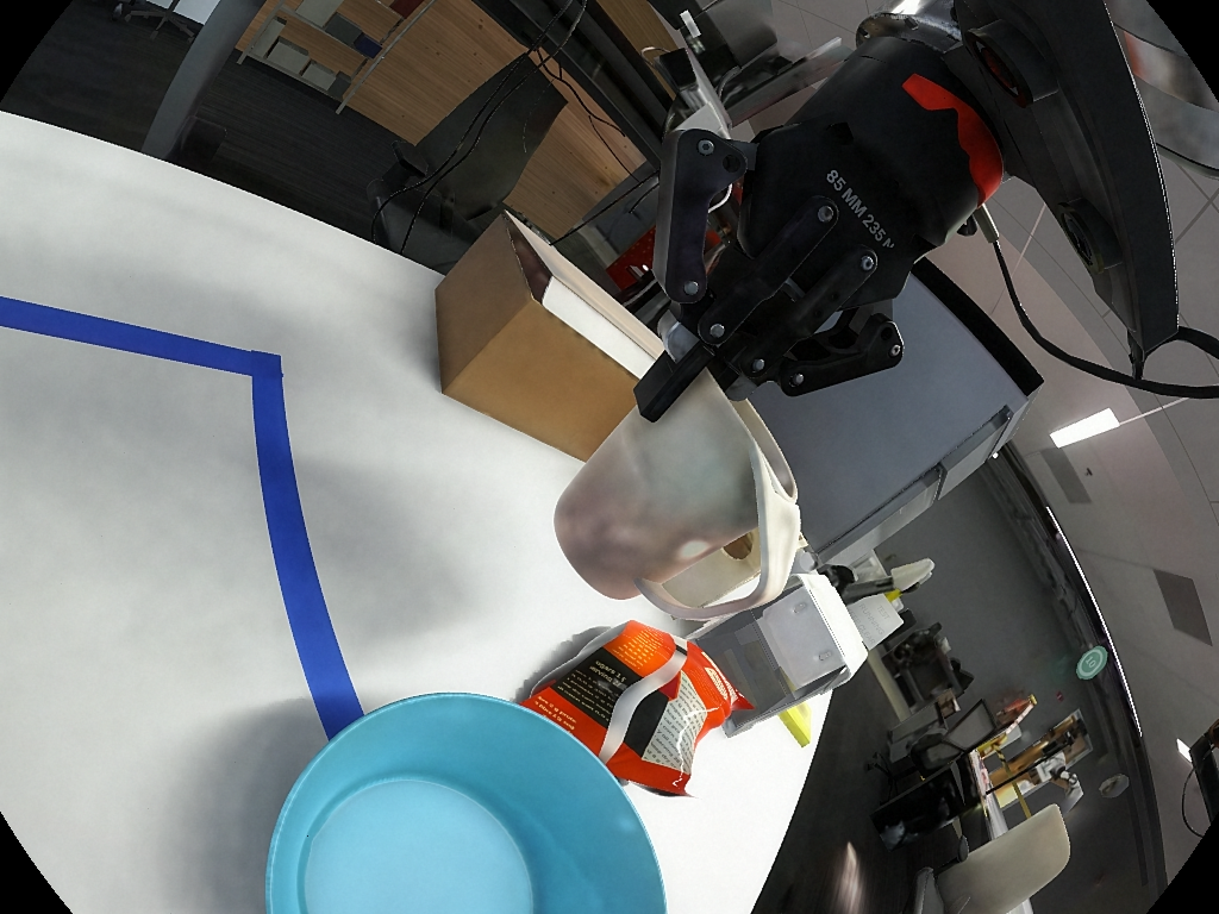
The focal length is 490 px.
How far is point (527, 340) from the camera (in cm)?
40.0
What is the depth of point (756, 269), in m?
0.15
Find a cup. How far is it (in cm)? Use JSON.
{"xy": [702, 486], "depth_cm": 17.9}
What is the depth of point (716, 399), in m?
0.17
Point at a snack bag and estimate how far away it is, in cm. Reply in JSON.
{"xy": [631, 708], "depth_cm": 26.0}
